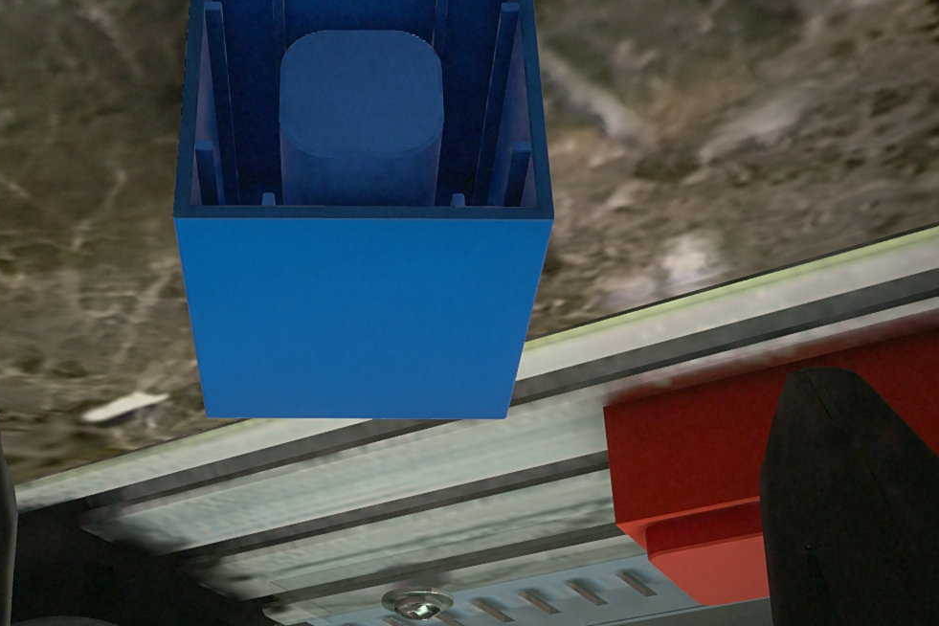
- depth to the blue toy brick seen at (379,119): 0.127 m.
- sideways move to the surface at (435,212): 0.005 m to the right.
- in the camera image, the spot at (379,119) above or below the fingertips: Above.
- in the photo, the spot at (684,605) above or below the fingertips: Below.
